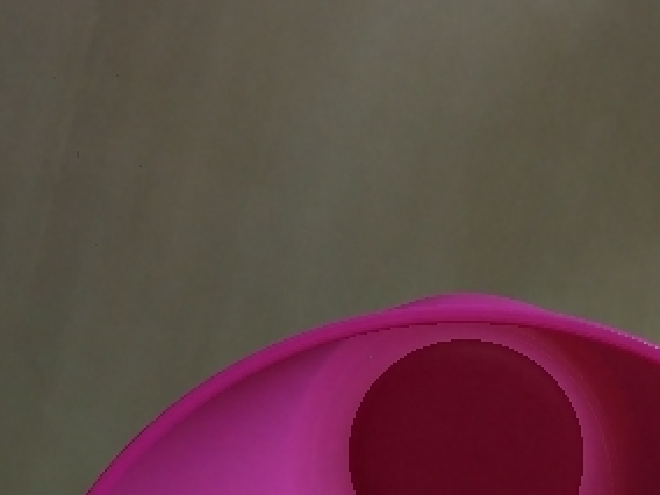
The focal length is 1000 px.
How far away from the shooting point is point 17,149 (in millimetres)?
213

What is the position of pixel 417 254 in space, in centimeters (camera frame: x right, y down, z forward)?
(1.8, 0.1, 20.5)

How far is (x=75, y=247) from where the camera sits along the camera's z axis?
21.3 cm

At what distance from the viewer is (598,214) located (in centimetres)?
20.0

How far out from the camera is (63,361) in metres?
0.214

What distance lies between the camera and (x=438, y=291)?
0.671ft

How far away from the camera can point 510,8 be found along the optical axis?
20.0cm

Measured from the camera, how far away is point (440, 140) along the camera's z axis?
7.99 inches

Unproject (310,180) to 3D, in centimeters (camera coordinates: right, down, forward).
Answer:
(-0.4, -1.4, 20.6)

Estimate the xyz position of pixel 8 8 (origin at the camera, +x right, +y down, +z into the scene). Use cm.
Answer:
(-6.5, -4.9, 21.2)

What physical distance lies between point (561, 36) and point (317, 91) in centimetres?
5.1

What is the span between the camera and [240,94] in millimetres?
207

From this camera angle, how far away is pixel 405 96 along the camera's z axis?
0.203 metres
